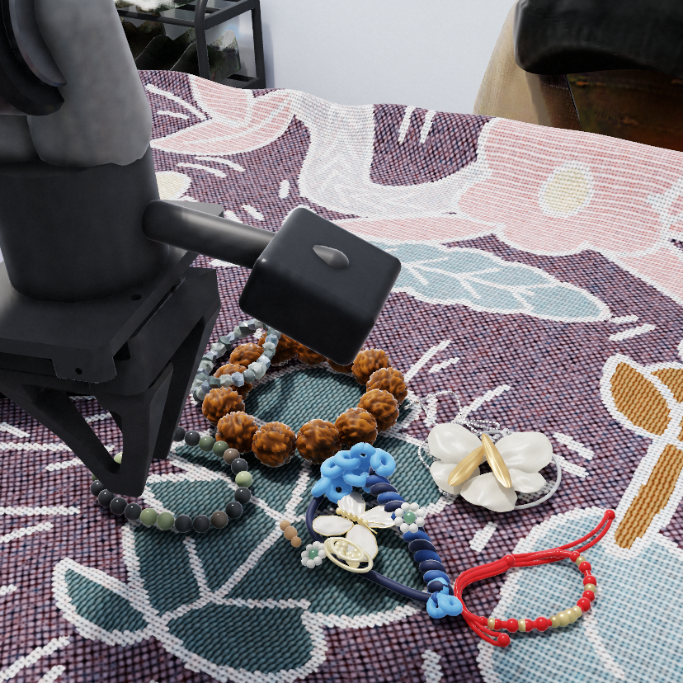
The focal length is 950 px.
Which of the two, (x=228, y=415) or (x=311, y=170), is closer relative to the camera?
(x=228, y=415)

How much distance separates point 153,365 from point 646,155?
42.4 cm

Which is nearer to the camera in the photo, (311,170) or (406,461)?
(406,461)

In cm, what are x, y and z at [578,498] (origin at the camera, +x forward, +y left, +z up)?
(42.4, -10.4, -6.9)

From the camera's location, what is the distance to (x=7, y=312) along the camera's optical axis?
311 millimetres

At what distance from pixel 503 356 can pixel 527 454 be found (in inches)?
3.73

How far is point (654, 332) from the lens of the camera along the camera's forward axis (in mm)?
523

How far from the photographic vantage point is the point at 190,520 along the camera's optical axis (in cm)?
40.9

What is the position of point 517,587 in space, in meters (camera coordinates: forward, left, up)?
(0.384, -0.070, -0.098)

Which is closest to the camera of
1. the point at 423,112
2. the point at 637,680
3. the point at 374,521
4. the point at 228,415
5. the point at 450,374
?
the point at 637,680

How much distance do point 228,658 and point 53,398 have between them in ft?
0.38

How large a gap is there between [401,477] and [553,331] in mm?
140

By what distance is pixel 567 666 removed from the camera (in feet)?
1.16

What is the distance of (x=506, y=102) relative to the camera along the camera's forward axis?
0.92 metres

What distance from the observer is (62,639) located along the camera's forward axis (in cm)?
36.5

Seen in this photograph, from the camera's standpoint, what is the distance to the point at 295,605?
380 millimetres

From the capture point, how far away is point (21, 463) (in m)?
0.45
